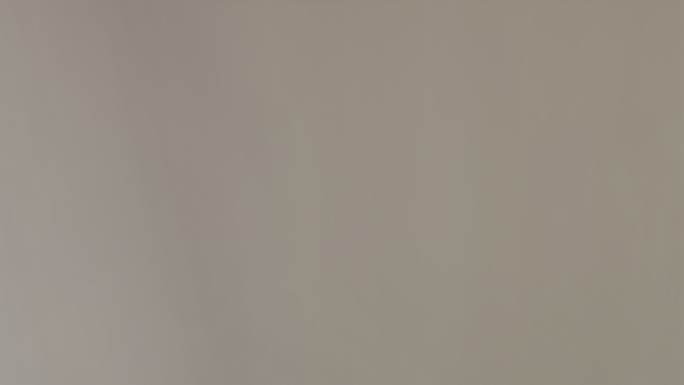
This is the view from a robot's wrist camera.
**In this picture, how far from the camera is the spot at pixel (329,138) (centimeters)? A rough figure will do. Say it as you would aloud.**
Two centimetres

**please estimate depth for the spot at pixel (321,136)
Measure in centimeters. A rough figure will do. Say it as you would aloud.**
Two centimetres

**Give me the range from the camera to the spot at pixel (461,121). Measure in centimeters. A rough figure will do. Say it as you would aloud.**
Two centimetres

**Find the distance between the spot at pixel (678,341) and the camera. Measure in centimeters. A rough figure will do. Say it as you would aloud.**
Three centimetres

**what's the real distance the spot at pixel (581,124) to the spot at pixel (678,341)
Measure in centimeters. A rough figure will do. Say it as you would aloud.**
One centimetre

**How far into the scene is the spot at pixel (448,27), counting from the camera (centimeters)? A rough figure will do. Say it as you would aloud.**
Two centimetres

**What's the z-distance of the spot at pixel (581,124) from the camera (centimeters)? A rough figure will do. Say it as you would aloud.**
Two centimetres

**camera to the spot at pixel (115,137) distance pls
Measure in centimeters. A rough figure will do. Say it as you would aloud.**
Two centimetres

